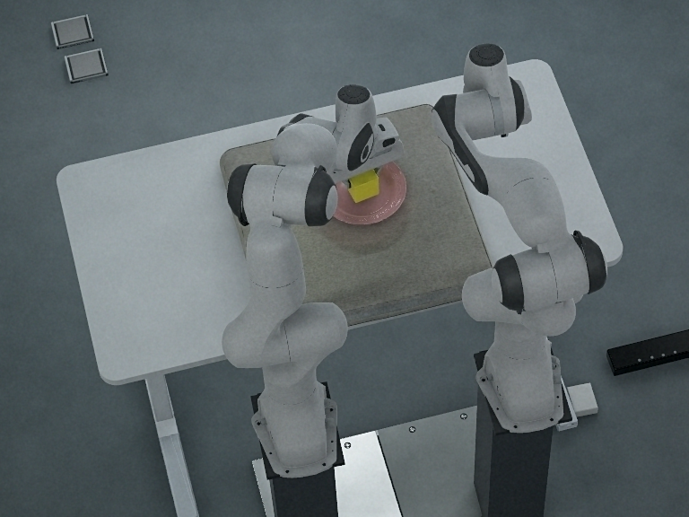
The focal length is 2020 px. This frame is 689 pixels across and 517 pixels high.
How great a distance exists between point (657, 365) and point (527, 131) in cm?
83.1

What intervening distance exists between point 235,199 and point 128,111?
183.8cm

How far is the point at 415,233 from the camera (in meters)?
4.511

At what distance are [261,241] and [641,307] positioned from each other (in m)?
1.688

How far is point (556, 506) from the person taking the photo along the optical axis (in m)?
4.983

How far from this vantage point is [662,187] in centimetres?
549.3

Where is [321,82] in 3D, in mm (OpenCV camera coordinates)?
(-65, -499, 5730)

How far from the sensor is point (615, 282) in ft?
17.494

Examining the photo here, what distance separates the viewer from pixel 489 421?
14.833 feet

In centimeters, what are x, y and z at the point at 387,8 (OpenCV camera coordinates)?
(12.4, -72.5, 586.9)

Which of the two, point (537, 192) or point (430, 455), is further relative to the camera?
point (430, 455)

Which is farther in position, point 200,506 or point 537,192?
point 200,506

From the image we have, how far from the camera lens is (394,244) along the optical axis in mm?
4497

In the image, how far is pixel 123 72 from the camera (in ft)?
18.943

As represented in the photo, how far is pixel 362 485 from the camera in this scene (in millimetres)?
5022

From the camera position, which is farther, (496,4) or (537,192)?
(496,4)

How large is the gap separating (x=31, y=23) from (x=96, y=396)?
1272 millimetres
